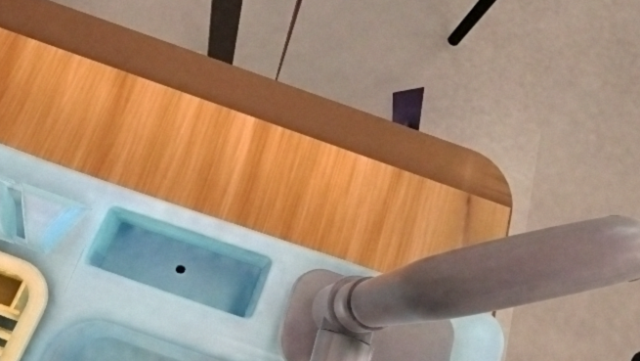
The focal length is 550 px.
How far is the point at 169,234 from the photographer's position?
0.321 meters

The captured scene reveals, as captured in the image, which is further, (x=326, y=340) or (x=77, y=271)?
(x=77, y=271)

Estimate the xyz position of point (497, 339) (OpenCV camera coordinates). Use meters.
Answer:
(0.096, 0.087, 0.317)

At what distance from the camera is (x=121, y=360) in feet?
1.053

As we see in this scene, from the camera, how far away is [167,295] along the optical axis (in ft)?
0.936

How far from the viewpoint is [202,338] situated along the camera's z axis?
28.3 centimetres

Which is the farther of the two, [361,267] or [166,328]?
[361,267]

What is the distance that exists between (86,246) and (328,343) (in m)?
0.136

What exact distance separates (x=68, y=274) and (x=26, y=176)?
59 mm

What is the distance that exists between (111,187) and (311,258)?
0.117 m

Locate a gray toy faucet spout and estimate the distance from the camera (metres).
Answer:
[496,283], 0.157 metres

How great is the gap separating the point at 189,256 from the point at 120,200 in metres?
0.059

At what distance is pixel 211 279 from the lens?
329 millimetres

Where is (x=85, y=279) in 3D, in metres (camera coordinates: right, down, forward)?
(-0.122, 0.051, 0.278)

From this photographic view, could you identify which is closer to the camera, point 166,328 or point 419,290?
point 419,290

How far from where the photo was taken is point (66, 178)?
290 mm

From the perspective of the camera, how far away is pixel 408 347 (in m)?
0.295

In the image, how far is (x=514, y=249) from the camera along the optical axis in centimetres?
15.9
